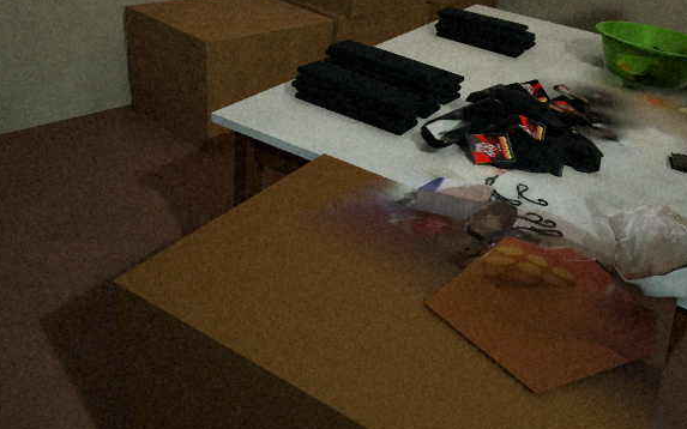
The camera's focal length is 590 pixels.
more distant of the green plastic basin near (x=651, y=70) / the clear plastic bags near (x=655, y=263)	the green plastic basin
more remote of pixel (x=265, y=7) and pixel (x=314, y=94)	pixel (x=265, y=7)
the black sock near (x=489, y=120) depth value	112.2 centimeters
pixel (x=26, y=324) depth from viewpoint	133.3 centimeters
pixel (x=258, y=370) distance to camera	62.8 centimeters
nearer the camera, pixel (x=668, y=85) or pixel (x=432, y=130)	pixel (x=432, y=130)
